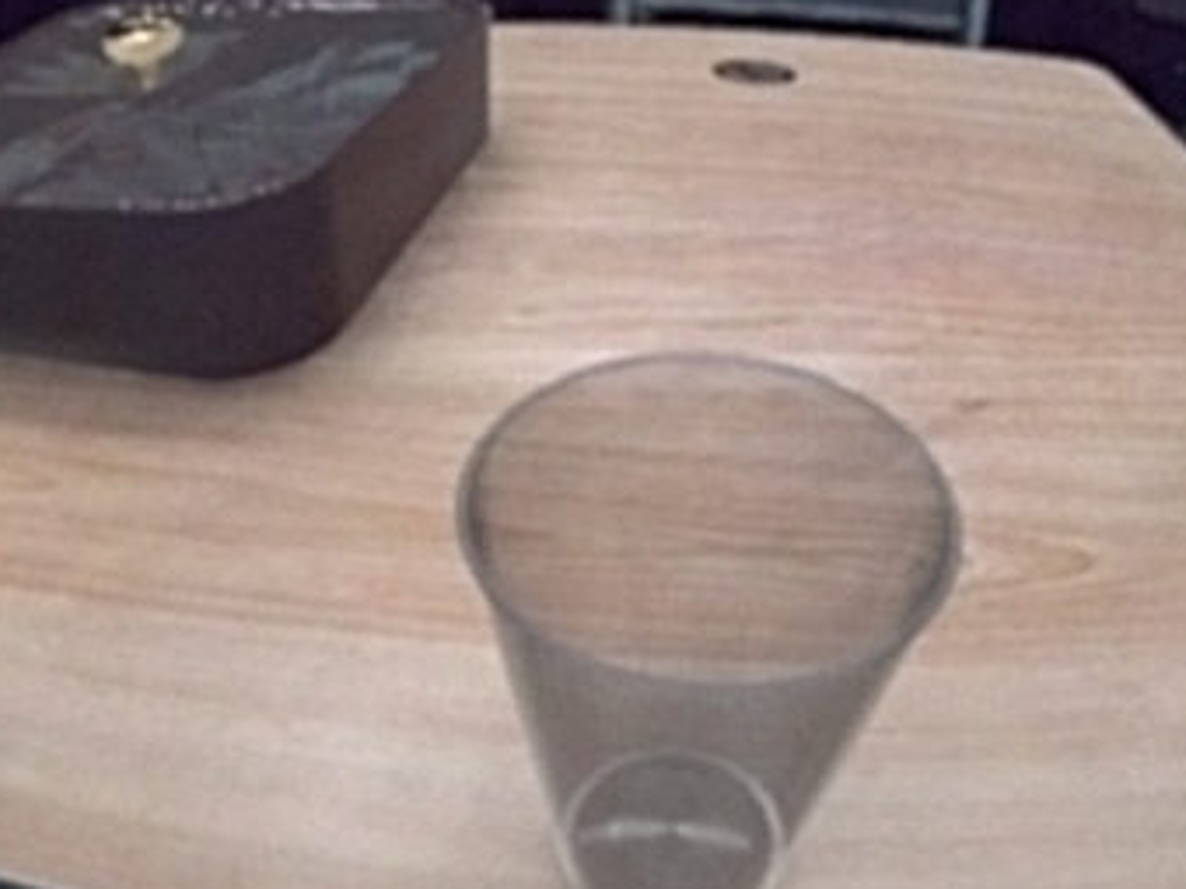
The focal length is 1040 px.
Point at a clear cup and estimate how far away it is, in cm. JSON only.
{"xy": [736, 558], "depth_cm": 18.9}
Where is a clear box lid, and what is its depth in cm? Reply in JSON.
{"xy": [127, 134], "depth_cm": 35.7}
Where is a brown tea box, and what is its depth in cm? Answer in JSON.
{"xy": [225, 285], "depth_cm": 30.5}
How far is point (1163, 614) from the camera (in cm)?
24.2
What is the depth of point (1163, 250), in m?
0.412
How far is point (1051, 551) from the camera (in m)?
0.263
